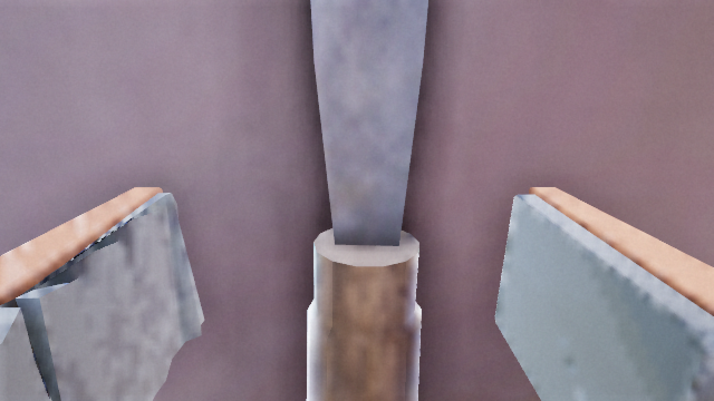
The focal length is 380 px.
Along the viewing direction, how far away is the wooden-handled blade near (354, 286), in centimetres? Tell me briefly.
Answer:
The estimated depth of the wooden-handled blade near (354, 286) from the camera is 6.9 centimetres.
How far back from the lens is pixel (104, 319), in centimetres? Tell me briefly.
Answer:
In camera coordinates, pixel (104, 319) has a depth of 4.2 centimetres.
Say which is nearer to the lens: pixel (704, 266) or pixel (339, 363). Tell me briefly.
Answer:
Looking at pixel (704, 266) and pixel (339, 363), the camera sits closer to pixel (704, 266).
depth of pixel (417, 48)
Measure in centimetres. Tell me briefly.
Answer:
From where the picture was taken, pixel (417, 48) is about 6.6 centimetres away.
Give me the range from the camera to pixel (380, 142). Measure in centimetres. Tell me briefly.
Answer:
The z-distance from the camera to pixel (380, 142) is 7.1 centimetres.
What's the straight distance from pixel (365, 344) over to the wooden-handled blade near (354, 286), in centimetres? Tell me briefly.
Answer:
The real-world distance between pixel (365, 344) and the wooden-handled blade near (354, 286) is approximately 1.2 centimetres.
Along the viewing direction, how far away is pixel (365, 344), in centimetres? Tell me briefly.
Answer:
The z-distance from the camera to pixel (365, 344) is 7.1 centimetres.
